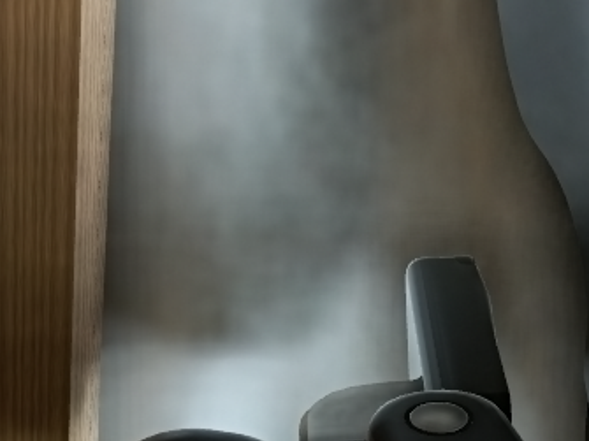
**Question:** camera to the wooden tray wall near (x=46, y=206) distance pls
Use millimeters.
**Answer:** 144 millimeters

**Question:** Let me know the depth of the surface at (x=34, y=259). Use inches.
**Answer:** 5.8 inches

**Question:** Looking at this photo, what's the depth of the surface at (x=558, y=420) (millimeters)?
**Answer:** 181 millimeters

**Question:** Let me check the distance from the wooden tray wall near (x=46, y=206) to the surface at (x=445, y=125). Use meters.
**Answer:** 0.051 meters

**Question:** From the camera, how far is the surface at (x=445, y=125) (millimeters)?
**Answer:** 173 millimeters

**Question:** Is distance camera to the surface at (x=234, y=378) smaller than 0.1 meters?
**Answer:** No

